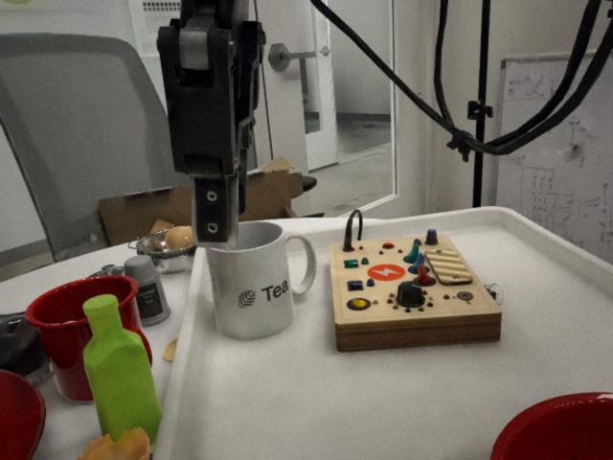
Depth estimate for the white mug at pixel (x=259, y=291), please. roughly 45.0 centimetres
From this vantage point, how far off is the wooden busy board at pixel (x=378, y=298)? roughly 46.1 centimetres
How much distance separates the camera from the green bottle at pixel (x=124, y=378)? roughly 32.2 centimetres
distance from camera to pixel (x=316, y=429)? roughly 34.9 centimetres
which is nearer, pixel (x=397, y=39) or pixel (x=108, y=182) pixel (x=108, y=182)
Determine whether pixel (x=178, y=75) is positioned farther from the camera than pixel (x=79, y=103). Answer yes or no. no
